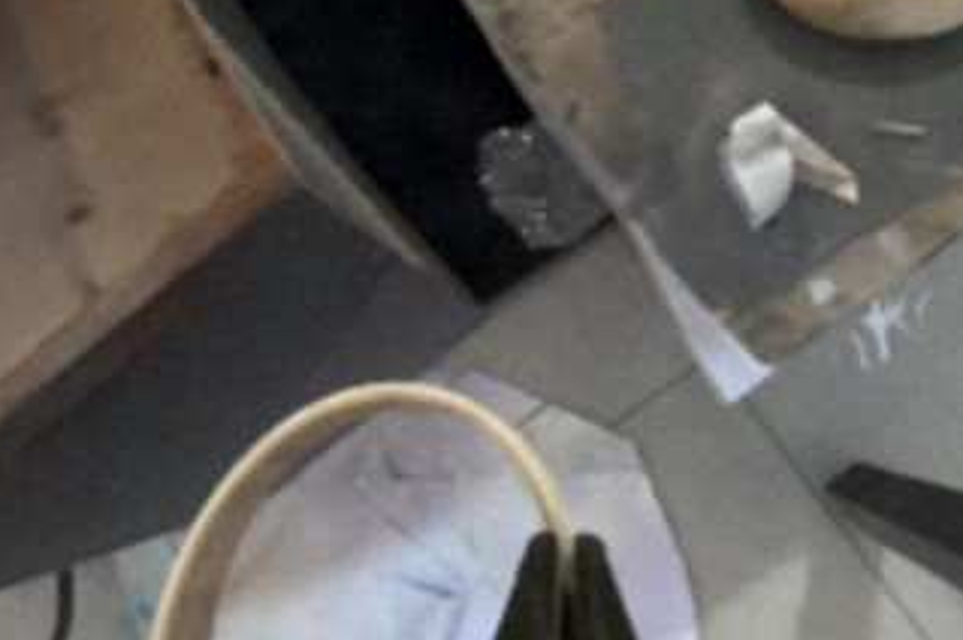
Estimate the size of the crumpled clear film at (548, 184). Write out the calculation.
Real span ~ 5.2 cm
Opposite edges: (497, 129), (588, 228)
Span in the image = sqrt((588 - 497)**2 + (228 - 129)**2) = 134 px
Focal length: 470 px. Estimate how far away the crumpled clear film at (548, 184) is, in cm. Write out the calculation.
Depth = focal length * real span / span in the image = 470 * 5.2 / 134 = 18.2 cm
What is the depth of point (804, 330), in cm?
15.0
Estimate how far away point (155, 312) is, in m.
0.205
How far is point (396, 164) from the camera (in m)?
0.638
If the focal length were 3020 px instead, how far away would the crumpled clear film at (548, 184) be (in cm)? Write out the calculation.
Depth = focal length * real span / span in the image = 3020 * 5.2 / 134 = 117.2 cm
